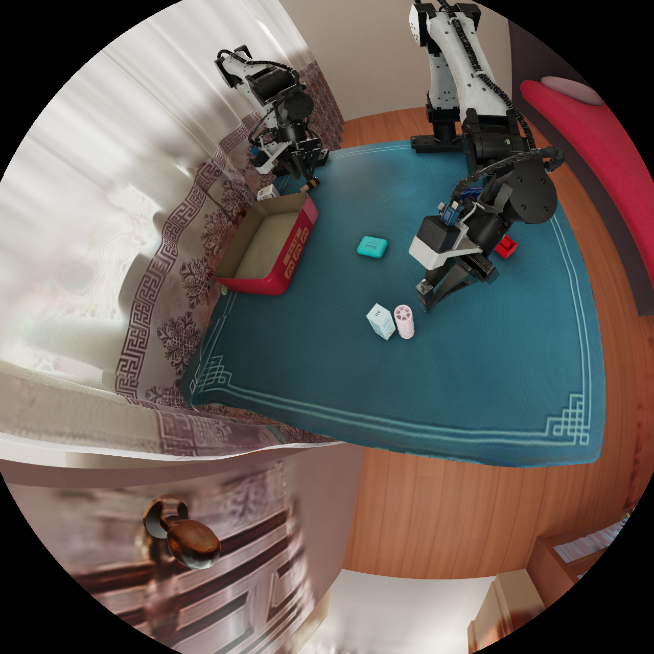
Question: Find the distance between the pink hair roller located at (403, 313) and the camera. Round it.
Answer: 31 centimeters.

Question: At what distance from the camera does the teal dental floss case located at (368, 242) appear? Round it.
Answer: 45 centimeters.

Question: How far away from the viewer does pixel (286, 379) sit? Round it.
Answer: 42 centimeters.

Question: Tell me the distance from the viewpoint to the light blue carton located at (383, 327). Round it.
Answer: 34 centimeters.

